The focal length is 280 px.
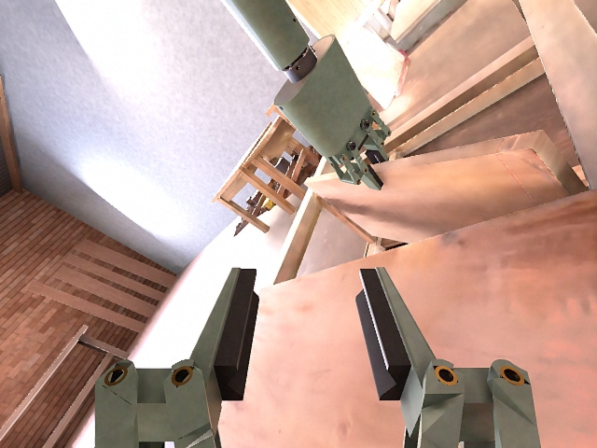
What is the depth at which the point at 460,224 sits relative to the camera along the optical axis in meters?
0.404

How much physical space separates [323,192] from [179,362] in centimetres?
60.6

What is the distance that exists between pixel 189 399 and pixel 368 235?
2.652 ft

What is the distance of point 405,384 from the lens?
3.77 inches

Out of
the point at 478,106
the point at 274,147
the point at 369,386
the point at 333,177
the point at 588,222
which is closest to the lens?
the point at 588,222

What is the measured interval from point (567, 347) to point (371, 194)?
0.364 metres

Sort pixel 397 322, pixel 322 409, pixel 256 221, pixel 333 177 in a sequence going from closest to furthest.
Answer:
pixel 397 322, pixel 322 409, pixel 333 177, pixel 256 221

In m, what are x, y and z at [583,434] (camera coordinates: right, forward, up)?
(0.140, 0.135, -0.103)

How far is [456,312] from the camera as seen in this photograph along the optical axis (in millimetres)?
221

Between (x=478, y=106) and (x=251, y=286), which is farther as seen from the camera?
(x=478, y=106)

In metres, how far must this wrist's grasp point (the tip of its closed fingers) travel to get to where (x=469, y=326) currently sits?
0.148

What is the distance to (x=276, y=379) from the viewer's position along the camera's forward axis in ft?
1.169

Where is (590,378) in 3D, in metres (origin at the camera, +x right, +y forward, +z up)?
(0.153, 0.144, -0.081)

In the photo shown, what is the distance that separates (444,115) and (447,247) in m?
0.335

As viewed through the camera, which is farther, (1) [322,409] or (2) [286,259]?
(2) [286,259]

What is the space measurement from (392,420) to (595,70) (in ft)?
1.251

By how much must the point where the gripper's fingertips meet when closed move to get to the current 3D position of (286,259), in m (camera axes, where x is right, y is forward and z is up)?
(-0.032, 0.500, -0.052)

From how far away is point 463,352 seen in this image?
20.0 centimetres

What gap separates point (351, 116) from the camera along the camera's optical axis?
0.338 meters

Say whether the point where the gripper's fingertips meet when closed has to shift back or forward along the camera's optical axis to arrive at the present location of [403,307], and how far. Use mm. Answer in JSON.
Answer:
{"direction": "back", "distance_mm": 30}

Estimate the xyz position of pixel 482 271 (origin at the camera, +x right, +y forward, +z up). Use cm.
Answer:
(15.0, 22.4, -3.8)

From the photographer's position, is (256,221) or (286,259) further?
(256,221)

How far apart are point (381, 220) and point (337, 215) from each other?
21.4 centimetres

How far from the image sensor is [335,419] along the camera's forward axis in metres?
0.251

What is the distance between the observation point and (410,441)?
0.092m

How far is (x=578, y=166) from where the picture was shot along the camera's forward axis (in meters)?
0.516

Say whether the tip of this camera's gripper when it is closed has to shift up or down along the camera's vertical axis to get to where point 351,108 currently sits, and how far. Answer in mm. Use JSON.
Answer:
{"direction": "up", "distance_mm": 169}
